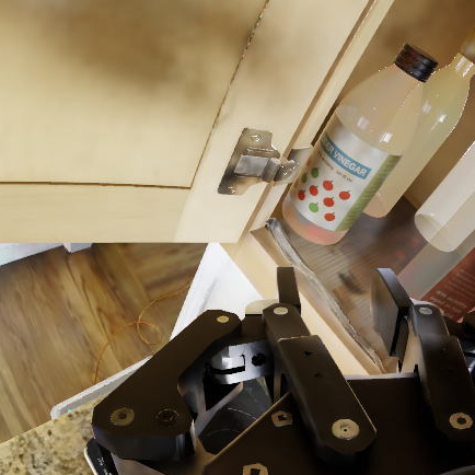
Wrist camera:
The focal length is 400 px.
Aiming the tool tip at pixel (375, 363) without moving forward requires 52 millimeters right and 109 millimeters down.
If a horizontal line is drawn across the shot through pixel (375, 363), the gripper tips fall above it.
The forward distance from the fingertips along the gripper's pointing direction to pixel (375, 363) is 88 millimeters.
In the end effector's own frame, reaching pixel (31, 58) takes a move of 147 millimeters left, 113 millimeters up and 28 millimeters forward.
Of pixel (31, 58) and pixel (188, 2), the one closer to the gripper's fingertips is pixel (188, 2).
